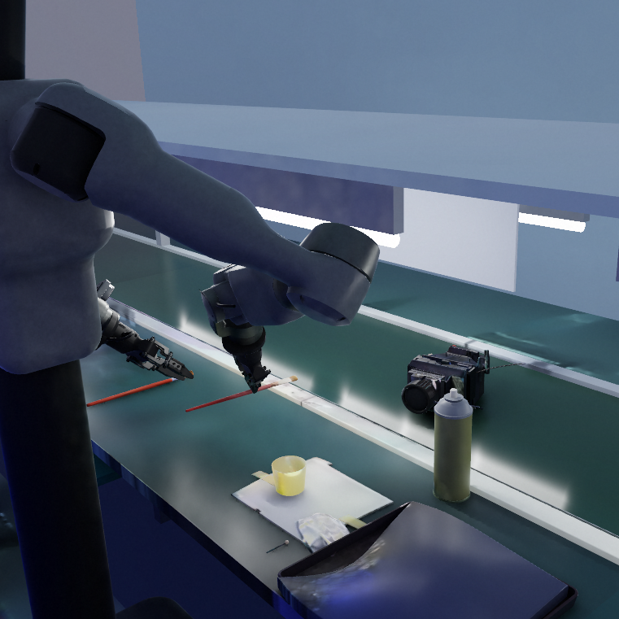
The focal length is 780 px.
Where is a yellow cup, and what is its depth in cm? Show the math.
Location: (288, 477)
Edges: (289, 455), (289, 495)
Size in the image = 495 - 455 = 40 px
True size ≈ 7.4 cm
Distance = focal length · true size / size in the image = 780 · 7.4 / 40 = 144.3 cm
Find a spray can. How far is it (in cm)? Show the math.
Location: (447, 447)
Edges: (451, 503), (453, 388)
Size in the image = √((453 - 451)² + (503 - 388)²) = 115 px
True size ≈ 20.2 cm
Distance = focal length · true size / size in the image = 780 · 20.2 / 115 = 137.0 cm
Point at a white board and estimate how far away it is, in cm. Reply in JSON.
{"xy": [346, 490], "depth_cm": 137.2}
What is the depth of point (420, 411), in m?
1.587
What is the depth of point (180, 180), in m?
0.895
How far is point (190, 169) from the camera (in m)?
0.912
